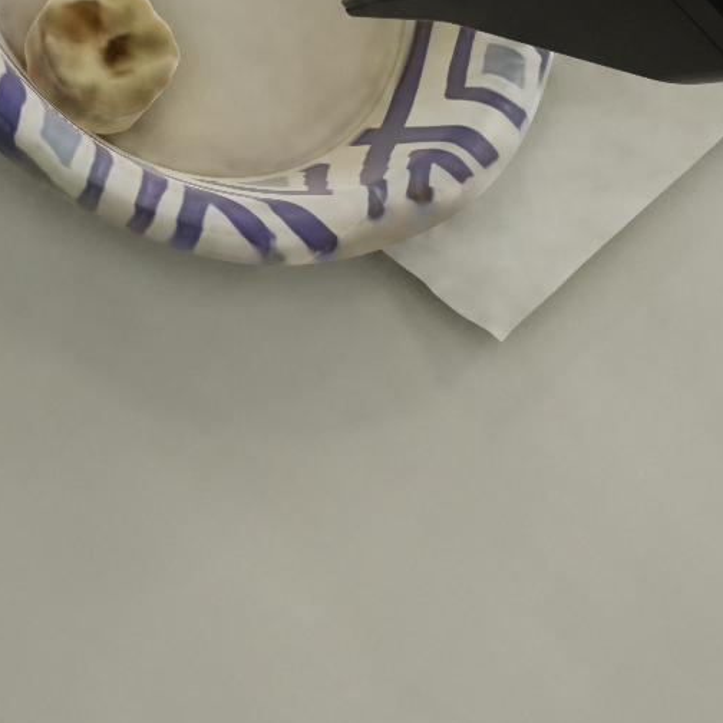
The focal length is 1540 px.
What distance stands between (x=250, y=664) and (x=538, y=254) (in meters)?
0.113

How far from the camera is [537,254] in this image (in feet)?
1.149

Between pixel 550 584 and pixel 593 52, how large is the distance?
0.189 metres

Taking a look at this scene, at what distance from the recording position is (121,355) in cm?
31.9

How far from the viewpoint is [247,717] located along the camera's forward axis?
310 mm

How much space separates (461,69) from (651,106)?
0.208ft

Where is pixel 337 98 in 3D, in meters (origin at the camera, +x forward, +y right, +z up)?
(0.354, -0.005, 0.060)

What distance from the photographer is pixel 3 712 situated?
29.0cm

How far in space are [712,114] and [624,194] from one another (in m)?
0.041

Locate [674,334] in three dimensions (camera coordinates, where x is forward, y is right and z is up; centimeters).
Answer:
(38.2, 7.7, 0.7)

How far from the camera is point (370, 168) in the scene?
0.328 metres

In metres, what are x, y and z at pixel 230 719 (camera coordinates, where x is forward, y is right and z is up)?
(0.308, -0.026, -0.072)

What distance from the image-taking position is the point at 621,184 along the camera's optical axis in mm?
365

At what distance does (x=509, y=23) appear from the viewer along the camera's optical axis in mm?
189

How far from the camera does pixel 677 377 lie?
37.9cm

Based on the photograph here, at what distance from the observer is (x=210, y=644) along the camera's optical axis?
0.310 meters

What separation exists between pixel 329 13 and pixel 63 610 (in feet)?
0.496
